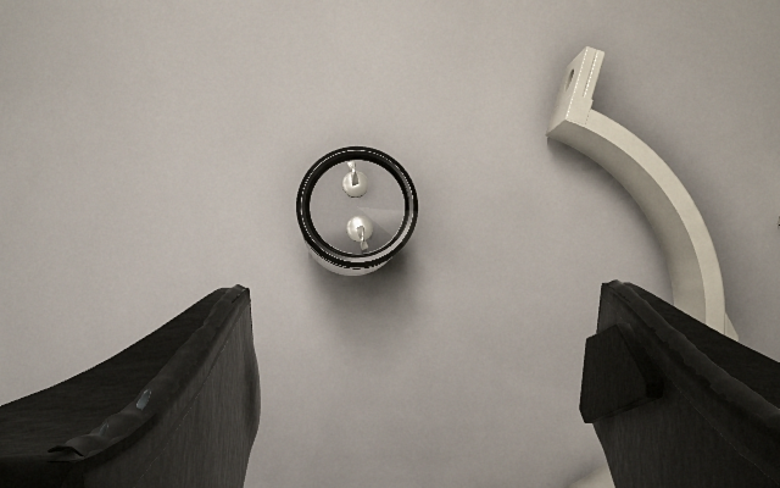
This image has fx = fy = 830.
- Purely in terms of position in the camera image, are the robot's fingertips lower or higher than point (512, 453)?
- The robot's fingertips are higher in the camera image.
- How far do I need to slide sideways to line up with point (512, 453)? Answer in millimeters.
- I'd say 28 millimeters right.
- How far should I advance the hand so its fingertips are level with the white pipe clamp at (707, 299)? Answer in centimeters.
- Something like 8.4 centimeters.
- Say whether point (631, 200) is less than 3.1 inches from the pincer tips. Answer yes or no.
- no
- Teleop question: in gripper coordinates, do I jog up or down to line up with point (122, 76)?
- In the gripper frame, the vertical direction toward point (122, 76) is up.
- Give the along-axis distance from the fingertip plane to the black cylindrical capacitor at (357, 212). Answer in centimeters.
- About 6.6 centimeters.
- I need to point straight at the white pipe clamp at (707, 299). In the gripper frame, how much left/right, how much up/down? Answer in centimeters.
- The gripper should go 7.7 centimeters right and 3.4 centimeters down.
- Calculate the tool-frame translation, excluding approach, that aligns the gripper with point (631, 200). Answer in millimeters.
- The sideways and vertical offset from the gripper's axis to point (631, 200) is 64 millimeters right and 17 millimeters down.
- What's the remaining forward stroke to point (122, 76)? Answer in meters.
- Roughly 0.119 meters ahead of the tips.
